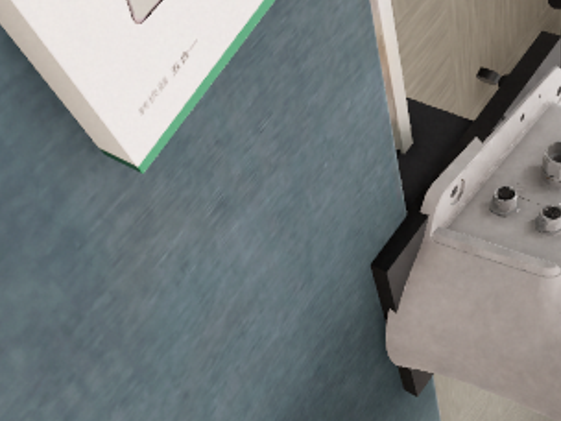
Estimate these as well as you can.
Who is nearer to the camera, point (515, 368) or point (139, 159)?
point (139, 159)
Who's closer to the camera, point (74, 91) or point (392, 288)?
point (74, 91)
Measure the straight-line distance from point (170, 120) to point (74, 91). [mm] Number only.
45
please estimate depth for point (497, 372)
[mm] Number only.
571
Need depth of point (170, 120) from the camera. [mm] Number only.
327
